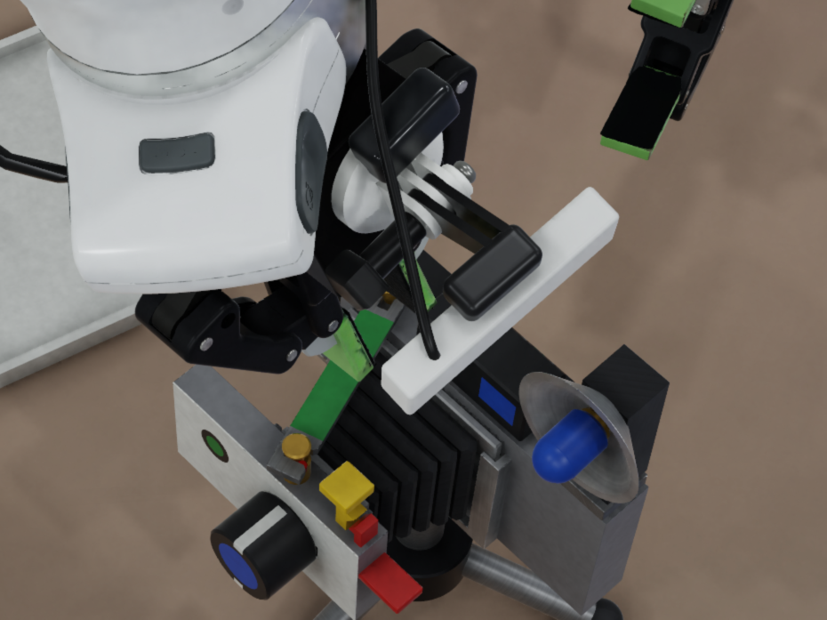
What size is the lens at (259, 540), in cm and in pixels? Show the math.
Physical size ≈ 3.4 cm
Opposite edges: (235, 511), (291, 579)
Size in pixels = √((291 − 235)² + (579 − 511)²) = 88 px
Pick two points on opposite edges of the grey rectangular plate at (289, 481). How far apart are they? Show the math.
Physical size ≈ 12.6 cm
Opposite edges: (179, 376), (413, 600)
Size in pixels = √((413 − 179)² + (600 − 376)²) = 324 px
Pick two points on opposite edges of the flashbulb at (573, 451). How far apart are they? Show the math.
Physical size ≈ 1.8 cm
Opposite edges: (552, 428), (586, 465)
Size in pixels = √((586 − 552)² + (465 − 428)²) = 50 px
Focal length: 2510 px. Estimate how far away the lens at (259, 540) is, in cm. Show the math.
Depth = focal length × physical size / size in pixels = 2510 × 3.4 / 88 = 97.0 cm
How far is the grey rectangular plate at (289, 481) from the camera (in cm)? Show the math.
Depth = focal length × physical size / size in pixels = 2510 × 12.6 / 324 = 97.6 cm
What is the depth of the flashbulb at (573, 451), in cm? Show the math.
Depth = focal length × physical size / size in pixels = 2510 × 1.8 / 50 = 90.4 cm
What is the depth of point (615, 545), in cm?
96.2
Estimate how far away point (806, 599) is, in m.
1.132
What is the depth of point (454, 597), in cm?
112.4
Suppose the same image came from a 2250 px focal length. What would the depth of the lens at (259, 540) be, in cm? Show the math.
Depth = focal length × physical size / size in pixels = 2250 × 3.4 / 88 = 86.9 cm
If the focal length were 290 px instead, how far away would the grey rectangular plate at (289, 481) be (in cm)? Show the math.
Depth = focal length × physical size / size in pixels = 290 × 12.6 / 324 = 11.3 cm
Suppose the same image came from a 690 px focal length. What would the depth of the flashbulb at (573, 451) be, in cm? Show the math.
Depth = focal length × physical size / size in pixels = 690 × 1.8 / 50 = 24.8 cm
